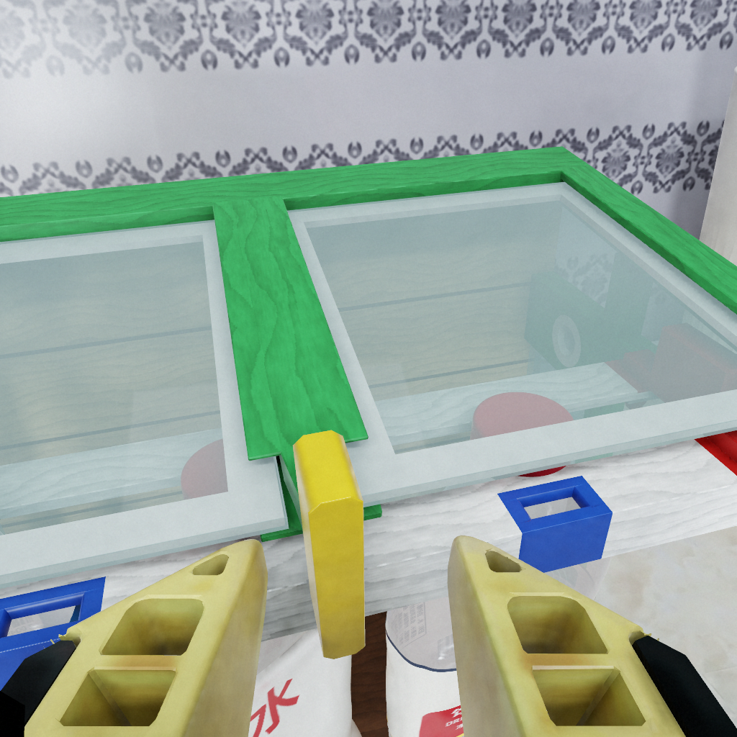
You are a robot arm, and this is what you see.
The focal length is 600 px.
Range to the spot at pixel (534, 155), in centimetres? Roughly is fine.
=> About 26 cm from the camera.
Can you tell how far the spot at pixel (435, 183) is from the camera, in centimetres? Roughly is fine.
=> Maybe 24 cm.
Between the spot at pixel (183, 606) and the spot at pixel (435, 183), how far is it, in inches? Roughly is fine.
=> The distance is about 8 in.
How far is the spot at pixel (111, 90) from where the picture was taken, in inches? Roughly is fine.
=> Its depth is about 19 in.
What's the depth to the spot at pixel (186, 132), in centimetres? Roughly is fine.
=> I'd estimate 52 cm.
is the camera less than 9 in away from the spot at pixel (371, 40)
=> No
